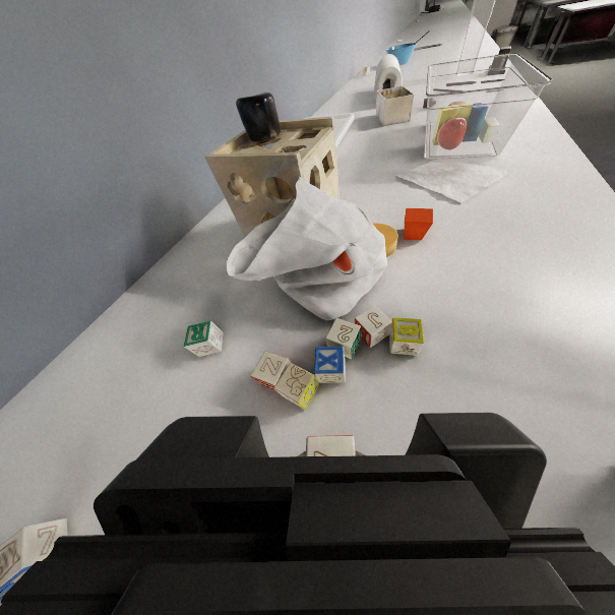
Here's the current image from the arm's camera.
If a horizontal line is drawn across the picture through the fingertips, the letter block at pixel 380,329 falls above it.
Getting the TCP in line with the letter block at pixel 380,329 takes 2.3 in right and 2.1 in up.
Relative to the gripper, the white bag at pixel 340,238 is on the right.
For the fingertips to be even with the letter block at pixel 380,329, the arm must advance 4.1 in.
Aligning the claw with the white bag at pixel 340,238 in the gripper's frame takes 0.7 in right and 5.9 in up.
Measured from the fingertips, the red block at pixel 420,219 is 13.3 in away.
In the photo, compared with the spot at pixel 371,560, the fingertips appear higher.
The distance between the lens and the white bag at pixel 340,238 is 10.0 in.
